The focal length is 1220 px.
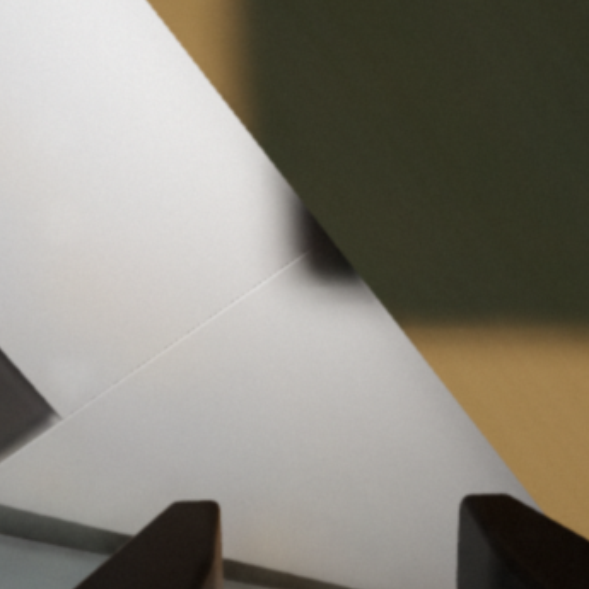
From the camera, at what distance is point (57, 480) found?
0.275 meters

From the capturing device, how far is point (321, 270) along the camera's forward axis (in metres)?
0.243

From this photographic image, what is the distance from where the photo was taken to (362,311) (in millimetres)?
244

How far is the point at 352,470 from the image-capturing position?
25.9 cm

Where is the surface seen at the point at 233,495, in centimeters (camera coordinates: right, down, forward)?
(-1.4, 4.4, 26.8)

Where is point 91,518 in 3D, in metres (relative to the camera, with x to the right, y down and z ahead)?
(-0.047, 0.051, 0.278)

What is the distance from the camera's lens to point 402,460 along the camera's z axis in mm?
256

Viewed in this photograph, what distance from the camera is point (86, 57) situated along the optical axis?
235 millimetres

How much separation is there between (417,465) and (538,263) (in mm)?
60

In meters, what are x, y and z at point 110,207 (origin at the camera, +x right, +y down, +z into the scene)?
(-0.037, -0.018, 0.246)

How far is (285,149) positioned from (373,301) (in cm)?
4.2

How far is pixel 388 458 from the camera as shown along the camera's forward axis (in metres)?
0.256

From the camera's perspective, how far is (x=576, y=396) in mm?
224

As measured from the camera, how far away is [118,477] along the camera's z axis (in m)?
0.272

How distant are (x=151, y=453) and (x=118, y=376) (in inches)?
0.77

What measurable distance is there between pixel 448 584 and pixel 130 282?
0.095m

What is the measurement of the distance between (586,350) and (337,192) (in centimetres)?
5.3
